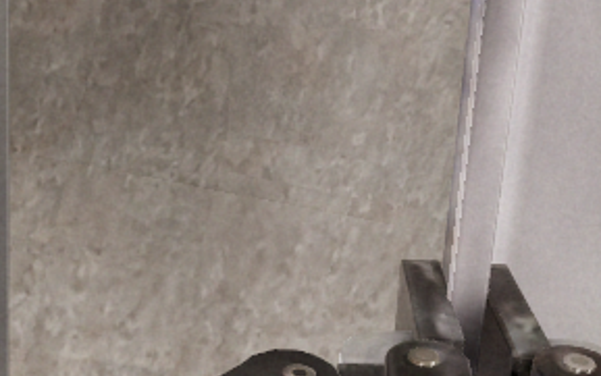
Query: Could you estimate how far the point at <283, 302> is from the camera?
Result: I'd estimate 143.2 centimetres.
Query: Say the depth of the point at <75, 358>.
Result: It's roughly 134.4 centimetres from the lens.
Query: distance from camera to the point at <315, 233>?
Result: Somewhere near 141.5 centimetres.
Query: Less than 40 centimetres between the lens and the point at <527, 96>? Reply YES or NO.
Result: YES
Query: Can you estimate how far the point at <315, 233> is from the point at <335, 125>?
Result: Looks like 17.6 centimetres.
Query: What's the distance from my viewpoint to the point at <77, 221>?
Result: 128.6 centimetres, roughly.
